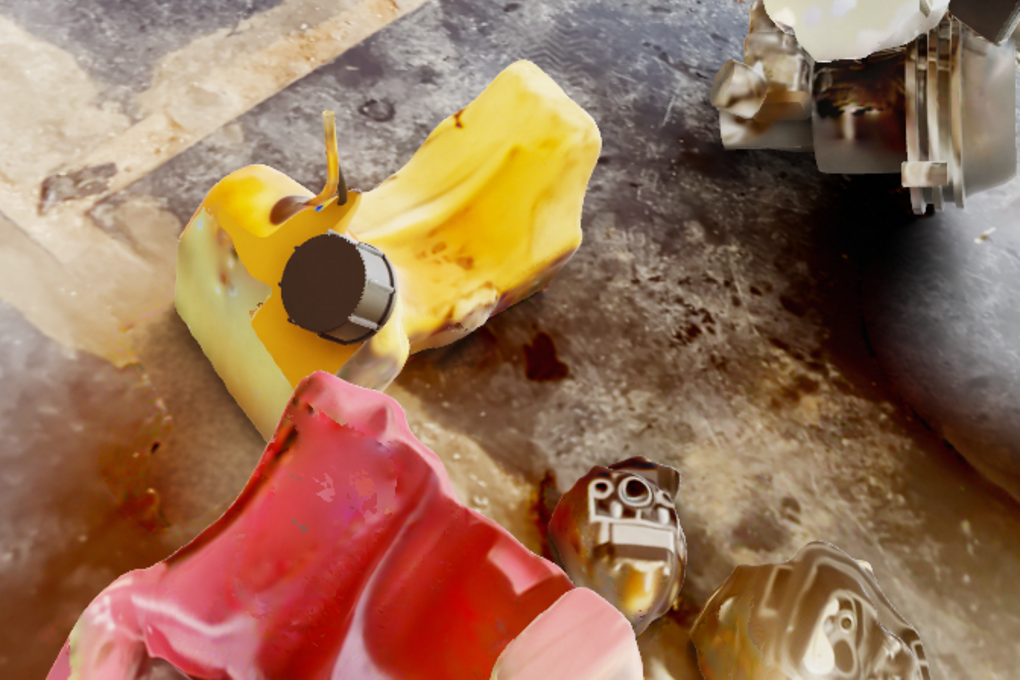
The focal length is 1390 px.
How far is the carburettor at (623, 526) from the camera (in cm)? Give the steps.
Real size: about 6.6 cm
Opposite edges: (573, 485), (684, 576)
Size in pixels = sqrt((684 - 573)^2 + (576 - 485)^2) = 144 px
Depth = focal length * real size / size in pixels = 1390 * 6.6 / 144 = 63.7 cm
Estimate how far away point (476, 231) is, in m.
0.747
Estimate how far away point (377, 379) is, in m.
0.646
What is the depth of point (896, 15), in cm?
77.3
